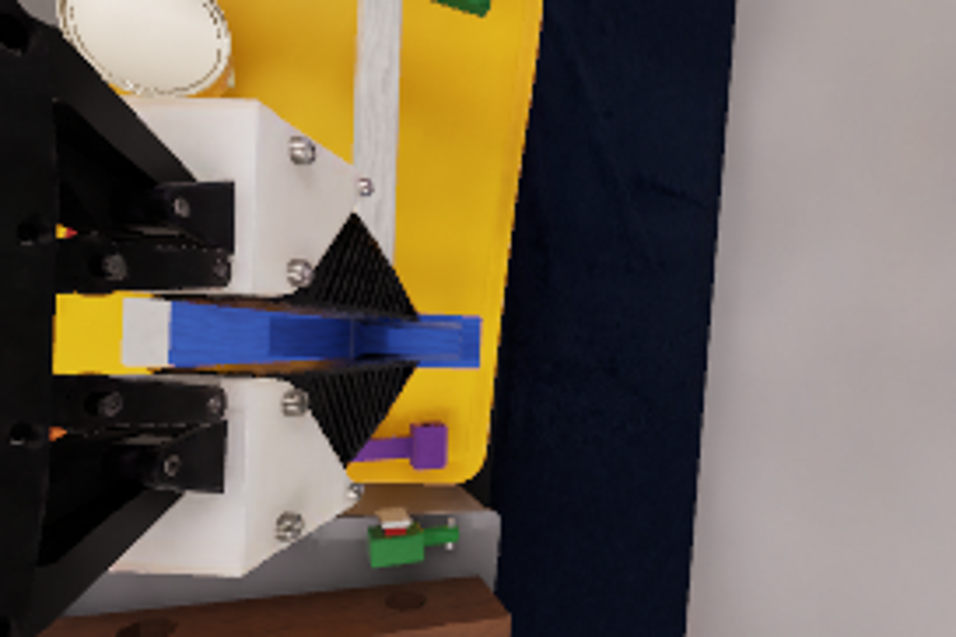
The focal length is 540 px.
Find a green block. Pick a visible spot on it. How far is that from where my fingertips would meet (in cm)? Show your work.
Where the fingertips would meet: at (386, 340), depth ≈ 24.6 cm
Green block: at (407, 547), depth ≈ 35.9 cm
Forward = object depth − fingertip depth = 35.9 − 24.6 = 11.3 cm
Right of the fingertips ≈ -2.4 cm
Down from the fingertips ≈ 13.7 cm
Distance = √(forward² + right² + down²) = √(11.3² + (-2.4)² + 13.7²) = 17.9 cm
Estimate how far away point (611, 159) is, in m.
0.597
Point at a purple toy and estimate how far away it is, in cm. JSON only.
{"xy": [428, 439], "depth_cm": 37.1}
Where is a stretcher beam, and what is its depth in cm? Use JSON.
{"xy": [372, 211], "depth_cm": 26.1}
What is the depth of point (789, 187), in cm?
63.0
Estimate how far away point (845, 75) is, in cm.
57.3
